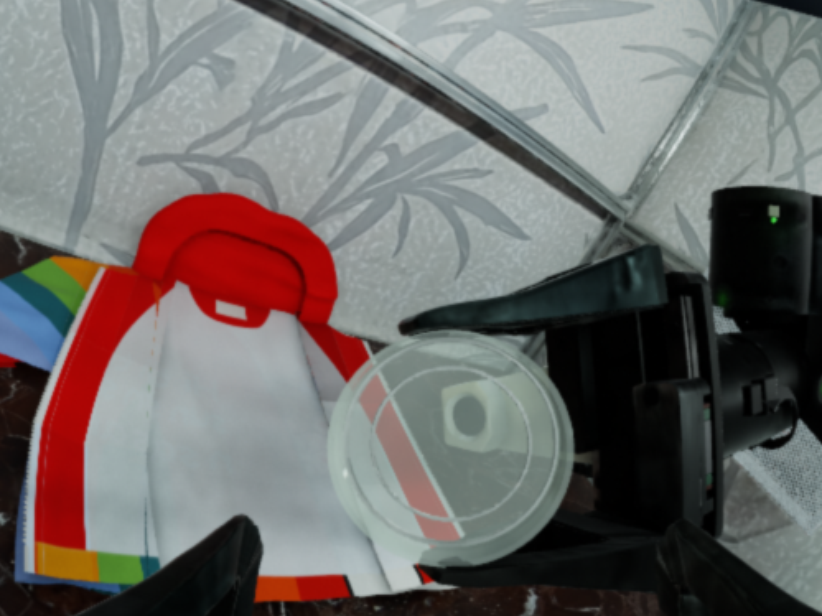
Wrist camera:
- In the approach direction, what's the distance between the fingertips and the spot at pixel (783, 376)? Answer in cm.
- 9 centimeters
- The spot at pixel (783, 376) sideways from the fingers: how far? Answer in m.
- 0.15 meters to the right
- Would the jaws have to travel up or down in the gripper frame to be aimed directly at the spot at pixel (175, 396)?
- down
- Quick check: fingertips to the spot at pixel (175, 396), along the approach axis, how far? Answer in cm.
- 25 centimeters
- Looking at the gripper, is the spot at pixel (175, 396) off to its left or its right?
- left
